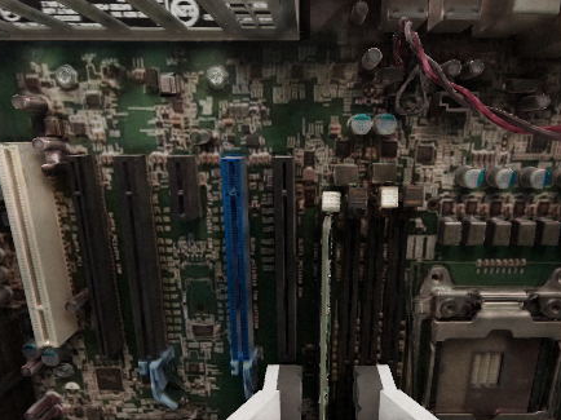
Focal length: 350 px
Which way to the surface at (x=498, y=163) from the tool tip, left or right?
Right

Can you tell me the distance from the gripper's fingers to the surface at (x=290, y=27)?
Approximately 14.0 centimeters

How far past the fingertips, in the pointing direction, is the surface at (x=498, y=163)?
Approximately 1.5 centimeters

Looking at the wrist camera feed, what's the up/down separation between the surface at (x=498, y=163) and the gripper's pointing line?
Up 9.1 centimeters

